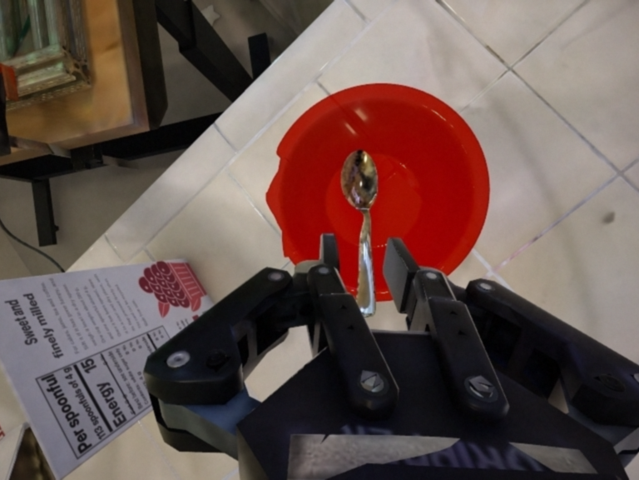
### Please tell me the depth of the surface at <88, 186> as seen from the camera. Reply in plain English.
Roughly 138.5 centimeters.

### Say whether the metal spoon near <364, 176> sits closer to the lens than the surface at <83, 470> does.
Yep

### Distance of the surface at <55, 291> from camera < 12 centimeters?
Nope

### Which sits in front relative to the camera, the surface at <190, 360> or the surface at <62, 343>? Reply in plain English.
Pretty sure it's the surface at <190, 360>.

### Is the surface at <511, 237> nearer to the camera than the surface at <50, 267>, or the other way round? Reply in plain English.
Going with the surface at <511, 237>.

